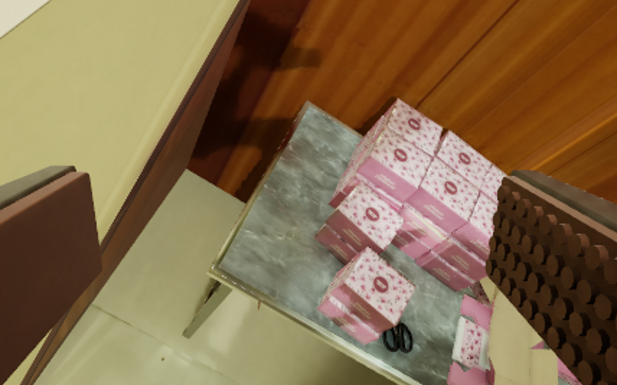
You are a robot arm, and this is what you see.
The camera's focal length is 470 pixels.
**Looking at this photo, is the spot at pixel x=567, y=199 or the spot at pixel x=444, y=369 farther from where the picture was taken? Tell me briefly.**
I think the spot at pixel x=444, y=369.

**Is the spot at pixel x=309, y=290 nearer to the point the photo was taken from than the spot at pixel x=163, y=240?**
yes

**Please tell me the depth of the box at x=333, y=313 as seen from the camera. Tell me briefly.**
Around 105.3 cm.

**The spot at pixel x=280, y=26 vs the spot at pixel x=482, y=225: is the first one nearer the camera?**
no

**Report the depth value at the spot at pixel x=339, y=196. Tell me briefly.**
The spot at pixel x=339, y=196 sits about 120.9 cm away.

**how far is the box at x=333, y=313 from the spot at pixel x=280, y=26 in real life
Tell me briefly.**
78.2 cm

